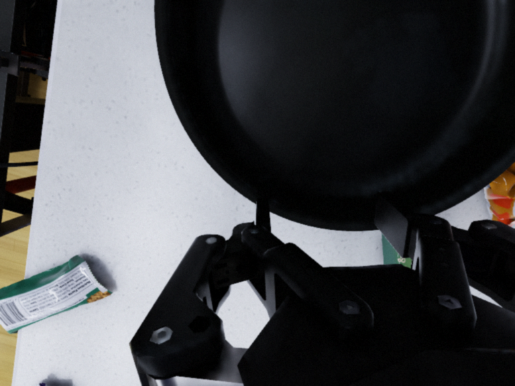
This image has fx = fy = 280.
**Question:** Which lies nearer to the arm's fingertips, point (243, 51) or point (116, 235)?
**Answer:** Point (243, 51).

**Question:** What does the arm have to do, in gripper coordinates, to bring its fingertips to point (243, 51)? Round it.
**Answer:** 5 cm to the left, 9 cm up, 11 cm forward.

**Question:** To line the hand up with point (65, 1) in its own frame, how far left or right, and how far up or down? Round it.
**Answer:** 20 cm to the left, 13 cm up.

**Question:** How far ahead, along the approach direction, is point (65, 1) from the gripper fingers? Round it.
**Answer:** 12 cm.

